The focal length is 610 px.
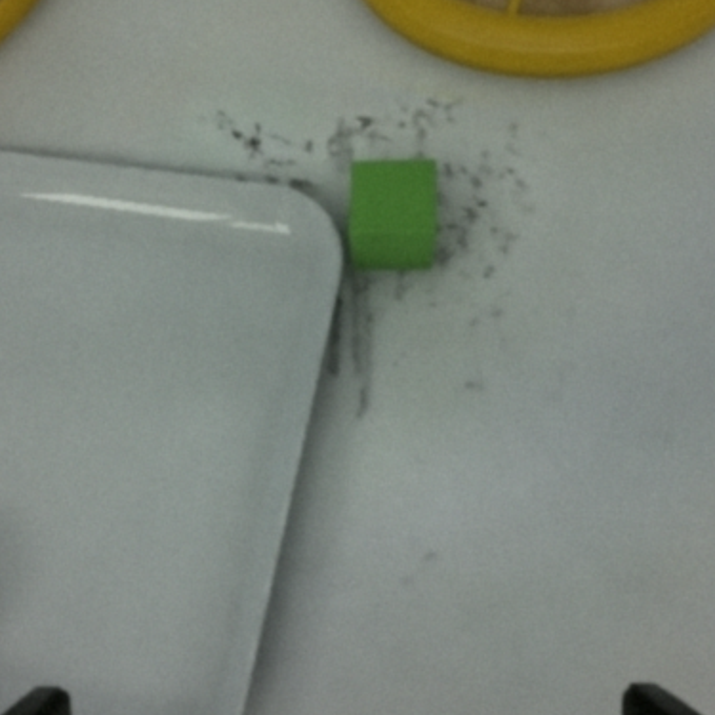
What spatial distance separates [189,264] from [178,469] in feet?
0.295

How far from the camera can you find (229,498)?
0.234 m

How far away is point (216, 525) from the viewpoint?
232 mm

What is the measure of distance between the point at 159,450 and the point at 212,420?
2.4cm

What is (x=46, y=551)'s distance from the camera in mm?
232

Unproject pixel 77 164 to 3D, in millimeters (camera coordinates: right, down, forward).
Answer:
(-126, -87, 266)

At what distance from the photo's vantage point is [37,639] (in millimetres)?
222

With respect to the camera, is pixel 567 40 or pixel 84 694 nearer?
pixel 84 694

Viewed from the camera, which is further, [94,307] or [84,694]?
[94,307]

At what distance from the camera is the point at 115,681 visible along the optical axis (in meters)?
0.217

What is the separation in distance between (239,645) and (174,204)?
0.592ft

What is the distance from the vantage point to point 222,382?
0.816 ft

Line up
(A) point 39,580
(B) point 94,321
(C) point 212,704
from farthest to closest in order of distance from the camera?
(B) point 94,321 > (A) point 39,580 > (C) point 212,704

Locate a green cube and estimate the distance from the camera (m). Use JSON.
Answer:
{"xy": [399, 220], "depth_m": 0.235}

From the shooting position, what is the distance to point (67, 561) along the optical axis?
23.0 cm

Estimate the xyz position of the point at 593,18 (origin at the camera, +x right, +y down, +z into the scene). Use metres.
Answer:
(0.104, -0.151, 0.277)

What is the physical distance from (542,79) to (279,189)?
13.6cm

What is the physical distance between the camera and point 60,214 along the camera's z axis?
10.87 inches
